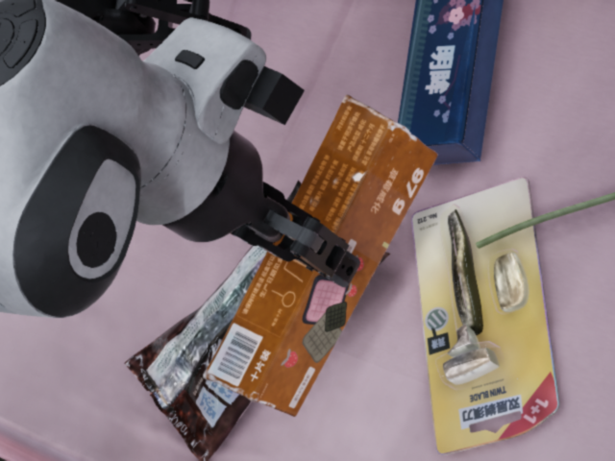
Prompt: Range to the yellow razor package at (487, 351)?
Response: The yellow razor package at (487, 351) sits about 1.71 m away.

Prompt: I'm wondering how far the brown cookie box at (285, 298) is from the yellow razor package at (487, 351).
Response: Just about 0.15 m.

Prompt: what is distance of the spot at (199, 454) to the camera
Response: Around 1.85 m.

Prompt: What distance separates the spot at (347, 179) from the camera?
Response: 1.67 m, roughly.

